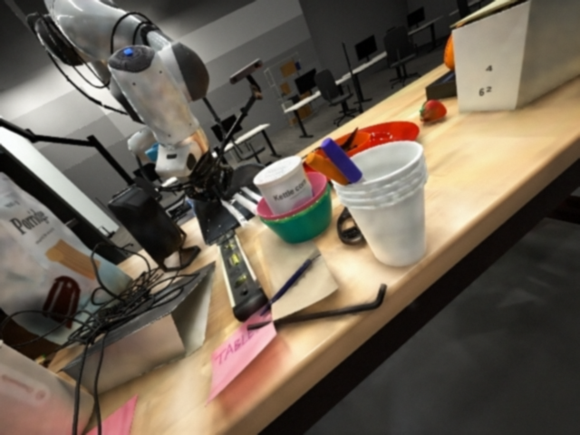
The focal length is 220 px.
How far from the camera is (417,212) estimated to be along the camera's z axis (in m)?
0.192

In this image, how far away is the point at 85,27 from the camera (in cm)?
44.5

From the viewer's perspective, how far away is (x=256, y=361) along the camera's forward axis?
21.5cm

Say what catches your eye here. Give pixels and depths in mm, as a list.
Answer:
- purple marker (339, 159): 162 mm
- hex key (314, 316): 220 mm
- black spirit level (240, 291): 287 mm
- white cups (395, 229): 197 mm

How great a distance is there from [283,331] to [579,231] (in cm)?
169.7

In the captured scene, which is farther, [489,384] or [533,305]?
[533,305]

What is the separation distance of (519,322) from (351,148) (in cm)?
112.0

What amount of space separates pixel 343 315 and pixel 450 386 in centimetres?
105.5

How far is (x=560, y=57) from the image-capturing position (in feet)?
1.142

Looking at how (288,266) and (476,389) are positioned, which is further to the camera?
(476,389)

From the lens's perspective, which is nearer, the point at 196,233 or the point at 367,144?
the point at 367,144

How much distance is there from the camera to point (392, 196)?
17.4cm

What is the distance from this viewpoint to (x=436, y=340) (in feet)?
3.325

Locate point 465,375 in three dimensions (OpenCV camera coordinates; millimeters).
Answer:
(701, 632, 880)

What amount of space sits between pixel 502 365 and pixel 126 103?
4.704 feet

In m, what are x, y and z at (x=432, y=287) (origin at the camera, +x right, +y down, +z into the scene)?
(0.169, 0.083, 0.261)

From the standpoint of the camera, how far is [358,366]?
25.0 centimetres

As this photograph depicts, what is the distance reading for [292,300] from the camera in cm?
23.9
